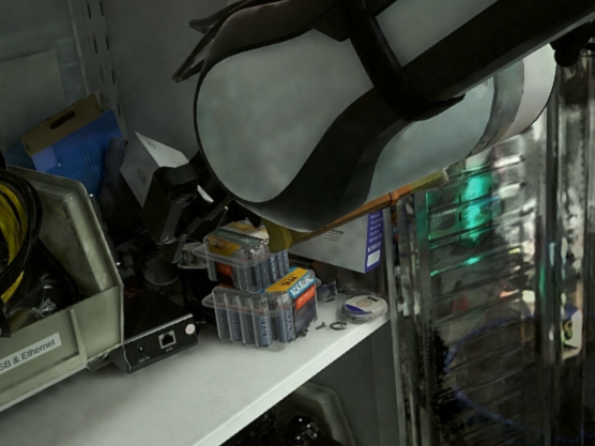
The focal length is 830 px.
As the crow flies, the surface at (334,27) to the black small electronic box near (152,314) is 51.3 centimeters.
Out of the surface at (295,209) and the surface at (444,6), closest to the camera is the surface at (444,6).
From the lens, the surface at (334,27) is about 30.3 centimeters away.
The black small electronic box near (152,314) sits 76.8 centimeters from the camera.
The distance separating the surface at (36,108) and the surface at (295,209) is roughly 64.2 centimeters.
